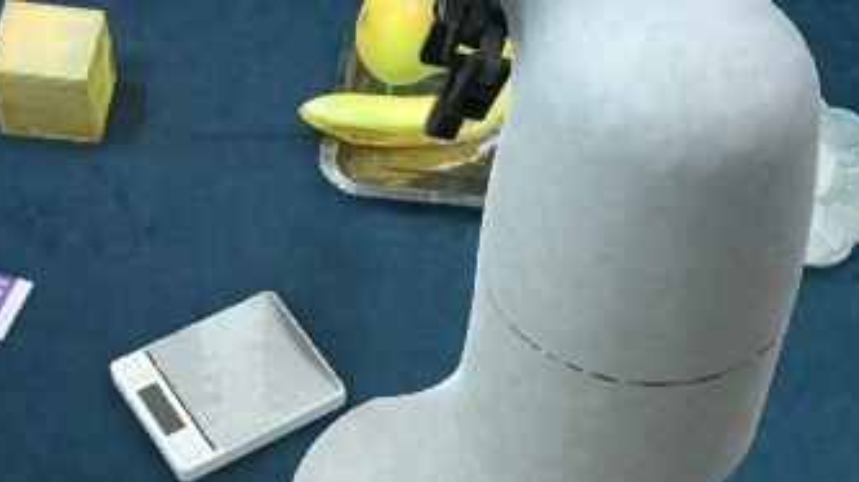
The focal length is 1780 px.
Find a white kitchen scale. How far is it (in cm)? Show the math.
Pixel: (261, 354)
Endpoints: (144, 425), (310, 342)
Apparent span = √((310 - 144)² + (425 - 342)²) = 186 px
Actual span ≈ 12.4 cm
Distance = focal length × actual span / apparent span = 1780 × 12.4 / 186 = 118.7 cm
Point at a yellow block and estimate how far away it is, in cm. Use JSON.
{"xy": [29, 76], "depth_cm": 126.1}
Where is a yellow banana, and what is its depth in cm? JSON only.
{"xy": [398, 122], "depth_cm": 131.7}
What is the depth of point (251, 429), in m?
1.178
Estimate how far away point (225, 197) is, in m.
1.304
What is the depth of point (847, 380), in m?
1.276
